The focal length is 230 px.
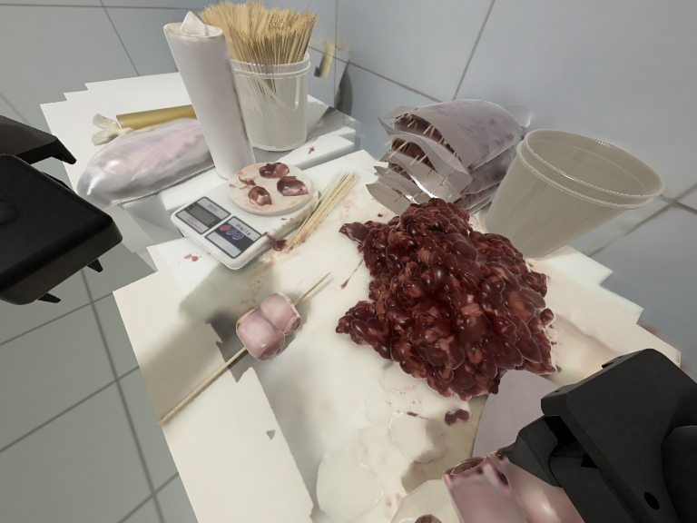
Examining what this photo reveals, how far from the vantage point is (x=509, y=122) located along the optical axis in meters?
0.43

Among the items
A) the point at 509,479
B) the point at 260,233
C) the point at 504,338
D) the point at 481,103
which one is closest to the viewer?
the point at 509,479

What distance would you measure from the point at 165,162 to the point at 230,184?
134 millimetres

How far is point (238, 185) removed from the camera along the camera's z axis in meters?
0.40

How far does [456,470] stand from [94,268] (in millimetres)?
305

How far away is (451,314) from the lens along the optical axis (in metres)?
0.26

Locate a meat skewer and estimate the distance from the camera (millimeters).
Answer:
(270, 327), 264 millimeters

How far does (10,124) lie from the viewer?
12.8 cm

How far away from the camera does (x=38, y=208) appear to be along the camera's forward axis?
3.31 inches

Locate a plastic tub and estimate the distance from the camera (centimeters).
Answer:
(550, 182), 31.0 centimeters

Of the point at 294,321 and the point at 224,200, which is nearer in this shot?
the point at 294,321

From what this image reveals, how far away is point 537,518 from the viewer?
0.433 ft

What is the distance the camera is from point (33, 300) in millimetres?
87

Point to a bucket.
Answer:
(279, 112)

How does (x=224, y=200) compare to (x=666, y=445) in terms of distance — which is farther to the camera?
(x=224, y=200)

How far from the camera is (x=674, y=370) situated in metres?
0.10

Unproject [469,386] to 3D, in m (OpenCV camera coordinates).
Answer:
(0.140, 0.144, 0.260)

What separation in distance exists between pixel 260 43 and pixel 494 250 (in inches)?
20.64

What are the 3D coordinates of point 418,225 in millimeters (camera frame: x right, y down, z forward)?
(102, -52, 325)

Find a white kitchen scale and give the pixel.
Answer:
(220, 226)

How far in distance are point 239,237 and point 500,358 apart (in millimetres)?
382
